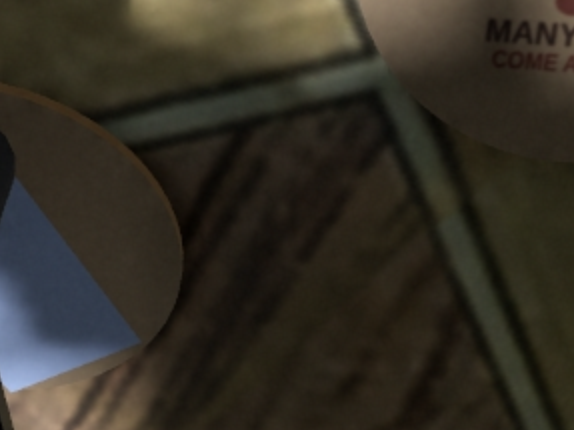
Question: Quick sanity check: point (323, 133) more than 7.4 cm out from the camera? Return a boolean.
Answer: True

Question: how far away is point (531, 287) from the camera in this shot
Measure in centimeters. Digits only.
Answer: 17.8

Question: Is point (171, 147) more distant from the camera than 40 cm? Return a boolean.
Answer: False

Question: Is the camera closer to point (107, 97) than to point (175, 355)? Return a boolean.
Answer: True

